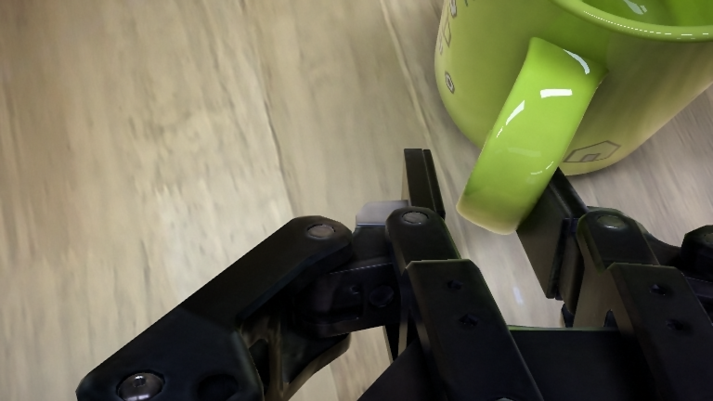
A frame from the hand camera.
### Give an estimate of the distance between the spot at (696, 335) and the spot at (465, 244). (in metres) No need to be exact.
Roughly 0.13 metres in a straight line.

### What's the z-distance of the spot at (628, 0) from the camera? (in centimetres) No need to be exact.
About 23 centimetres.

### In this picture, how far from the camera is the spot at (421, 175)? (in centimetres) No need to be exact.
Maybe 15 centimetres.

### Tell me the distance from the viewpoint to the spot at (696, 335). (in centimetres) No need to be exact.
Somewhere near 9 centimetres.

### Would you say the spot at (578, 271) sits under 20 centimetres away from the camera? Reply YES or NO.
YES

